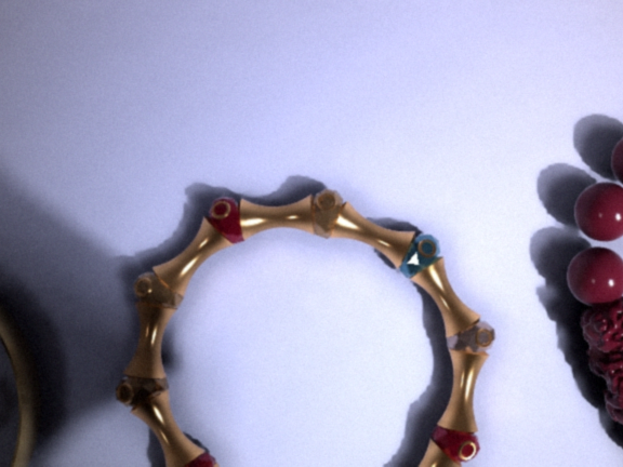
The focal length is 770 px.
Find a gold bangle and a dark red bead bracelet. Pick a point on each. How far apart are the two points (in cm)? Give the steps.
Gold bangle: at (21, 348), depth ~ 14.9 cm
Dark red bead bracelet: at (610, 334), depth ~ 14.8 cm
Difference across the image ~ 11.4 cm
Depth difference = 14.9 - 14.8 = 0.1 cm
Straight-line distance = sqrt(difference across the image**2 + depth difference**2) = sqrt(11.4**2 + 0.1**2) = 11.4 cm
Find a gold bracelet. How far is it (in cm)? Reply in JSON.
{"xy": [150, 378], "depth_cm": 14.8}
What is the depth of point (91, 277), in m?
0.155
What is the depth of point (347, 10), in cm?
16.1
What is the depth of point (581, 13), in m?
0.164
